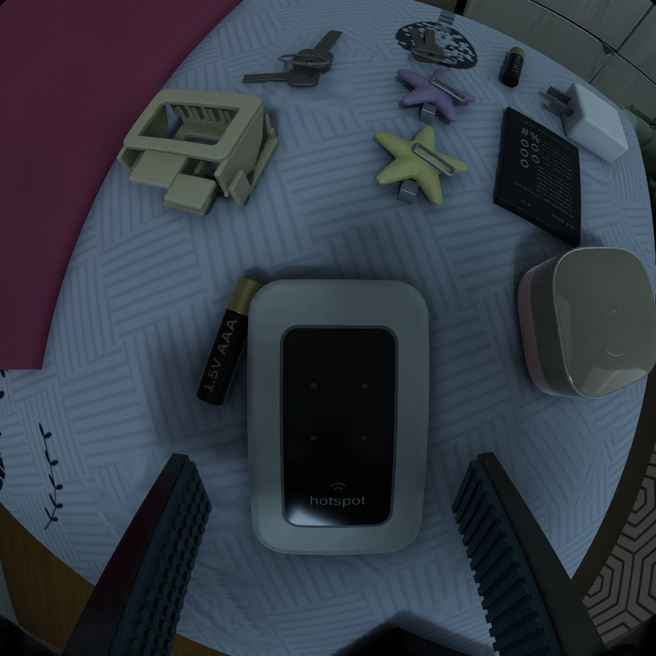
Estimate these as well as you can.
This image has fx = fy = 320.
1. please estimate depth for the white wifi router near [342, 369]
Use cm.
9.3
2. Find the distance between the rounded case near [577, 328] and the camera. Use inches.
3.2
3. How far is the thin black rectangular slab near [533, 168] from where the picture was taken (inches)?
4.4
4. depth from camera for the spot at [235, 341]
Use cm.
9.9
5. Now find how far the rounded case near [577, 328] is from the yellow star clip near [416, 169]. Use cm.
8.0
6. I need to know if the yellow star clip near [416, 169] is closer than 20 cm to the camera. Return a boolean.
True
